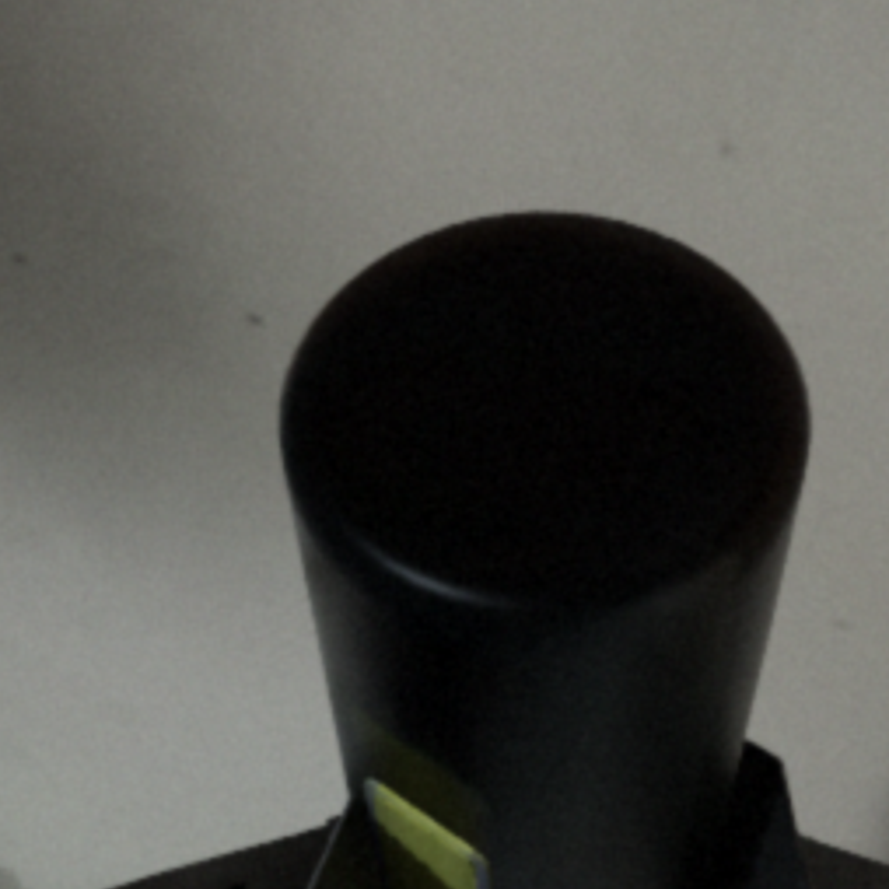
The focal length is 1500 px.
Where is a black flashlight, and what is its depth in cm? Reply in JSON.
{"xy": [519, 572], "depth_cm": 6.5}
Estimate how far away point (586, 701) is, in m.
0.07
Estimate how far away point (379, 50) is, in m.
0.20
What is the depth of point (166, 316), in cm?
23.3
